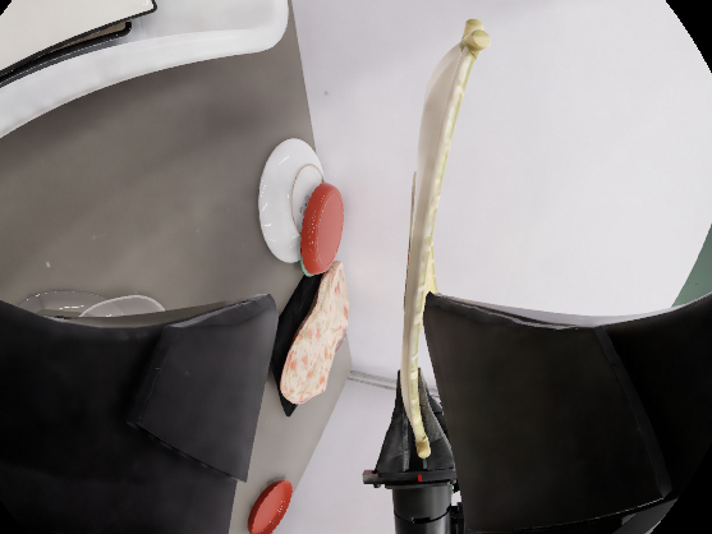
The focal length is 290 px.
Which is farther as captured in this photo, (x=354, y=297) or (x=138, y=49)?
(x=354, y=297)

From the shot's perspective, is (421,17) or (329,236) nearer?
(421,17)

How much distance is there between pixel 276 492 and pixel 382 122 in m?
0.813

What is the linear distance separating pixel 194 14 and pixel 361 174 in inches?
16.22

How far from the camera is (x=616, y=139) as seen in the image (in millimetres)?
313

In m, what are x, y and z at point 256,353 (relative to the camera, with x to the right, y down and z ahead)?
(-0.027, 0.024, 0.073)

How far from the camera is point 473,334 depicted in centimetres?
6.2

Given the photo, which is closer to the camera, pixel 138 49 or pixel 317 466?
pixel 138 49

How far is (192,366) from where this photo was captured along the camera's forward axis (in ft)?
0.127

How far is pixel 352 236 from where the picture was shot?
2.050 feet

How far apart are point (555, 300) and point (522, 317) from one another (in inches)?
25.82

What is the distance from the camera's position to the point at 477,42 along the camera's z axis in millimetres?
69

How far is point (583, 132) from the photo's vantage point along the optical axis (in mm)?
335

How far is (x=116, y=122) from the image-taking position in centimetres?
16.4

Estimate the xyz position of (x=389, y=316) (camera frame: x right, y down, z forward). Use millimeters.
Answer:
(87, 128, 739)

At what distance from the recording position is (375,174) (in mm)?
519

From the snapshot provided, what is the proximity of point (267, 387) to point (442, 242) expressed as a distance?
1.420 ft
